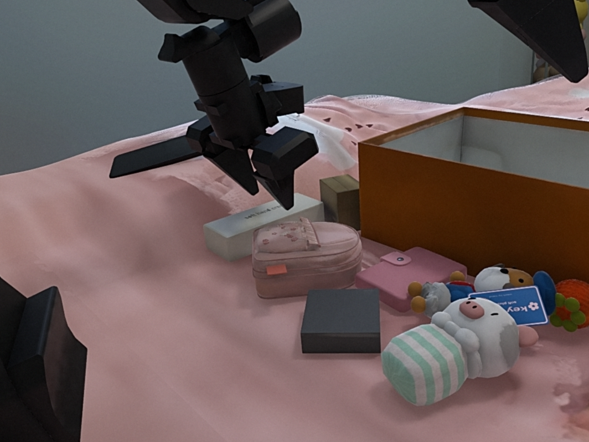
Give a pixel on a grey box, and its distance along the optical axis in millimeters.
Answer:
[355, 307], 502 millimeters

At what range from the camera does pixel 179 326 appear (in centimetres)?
53.8

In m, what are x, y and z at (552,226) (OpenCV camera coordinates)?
(0.220, 0.005, 0.490)

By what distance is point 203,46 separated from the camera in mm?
560

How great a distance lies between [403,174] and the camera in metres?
0.598

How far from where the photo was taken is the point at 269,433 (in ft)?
1.323

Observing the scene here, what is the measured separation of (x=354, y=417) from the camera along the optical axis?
410mm

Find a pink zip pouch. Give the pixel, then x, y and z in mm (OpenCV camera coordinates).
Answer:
(299, 269), at (5, 46, 552)

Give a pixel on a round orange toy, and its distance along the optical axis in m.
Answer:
[572, 292], 0.464 m

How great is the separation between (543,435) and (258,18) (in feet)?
1.488

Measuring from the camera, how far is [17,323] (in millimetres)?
239

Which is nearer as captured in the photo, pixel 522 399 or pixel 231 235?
pixel 522 399

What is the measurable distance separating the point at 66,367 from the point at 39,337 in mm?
32

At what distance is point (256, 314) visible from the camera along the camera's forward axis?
54.6cm

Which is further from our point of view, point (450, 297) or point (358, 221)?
point (358, 221)

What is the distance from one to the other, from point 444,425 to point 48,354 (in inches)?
10.85

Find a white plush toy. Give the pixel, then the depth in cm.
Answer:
(487, 331), 41.0 cm

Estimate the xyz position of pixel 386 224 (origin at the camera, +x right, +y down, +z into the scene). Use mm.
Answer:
(102, 4, 643)

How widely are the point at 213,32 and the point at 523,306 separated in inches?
14.98

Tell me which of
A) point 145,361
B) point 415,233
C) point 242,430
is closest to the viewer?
point 242,430

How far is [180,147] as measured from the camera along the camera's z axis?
82.6cm
